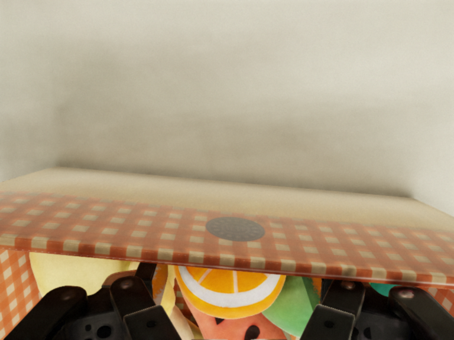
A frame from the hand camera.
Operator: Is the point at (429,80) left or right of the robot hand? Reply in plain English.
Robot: To reach the point at (429,80), the hand has to go right.
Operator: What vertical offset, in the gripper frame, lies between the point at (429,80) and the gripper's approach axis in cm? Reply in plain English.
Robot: From the hand camera's perspective, the point at (429,80) is offset from the gripper centerline by 7.7 centimeters up.
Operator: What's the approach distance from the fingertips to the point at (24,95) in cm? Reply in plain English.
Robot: Along the gripper's pointing direction, the point at (24,95) lies ahead of the fingertips by 4.2 centimeters.
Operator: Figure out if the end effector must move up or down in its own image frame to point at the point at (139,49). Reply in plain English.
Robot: In the wrist camera image, pointing straight at the point at (139,49) requires the gripper to move up.
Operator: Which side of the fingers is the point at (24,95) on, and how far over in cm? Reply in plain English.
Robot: The left/right gap between the gripper fingers and the point at (24,95) measures 11.2 centimeters to the left.
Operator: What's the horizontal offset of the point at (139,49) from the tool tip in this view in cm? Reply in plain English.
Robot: Taken left-right from the claw, the point at (139,49) is located 4.8 centimeters to the left.
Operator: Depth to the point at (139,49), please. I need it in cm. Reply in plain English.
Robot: Measured from the camera, the point at (139,49) is 20.0 centimeters away.
